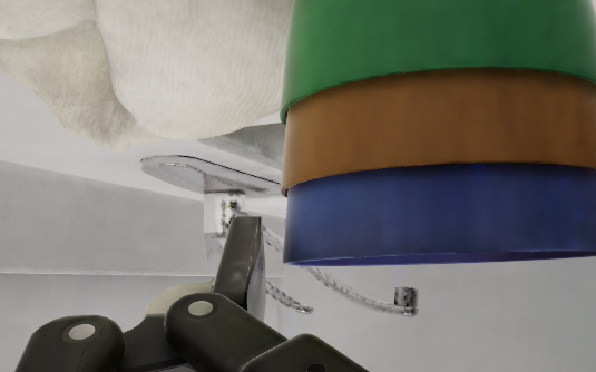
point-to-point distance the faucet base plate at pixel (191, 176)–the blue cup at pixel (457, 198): 0.543m
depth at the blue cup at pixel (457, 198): 0.125m
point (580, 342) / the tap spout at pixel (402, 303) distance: 0.943m
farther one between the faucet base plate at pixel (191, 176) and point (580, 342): Point (580, 342)
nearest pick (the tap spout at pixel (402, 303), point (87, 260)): The tap spout at pixel (402, 303)
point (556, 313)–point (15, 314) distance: 1.093m
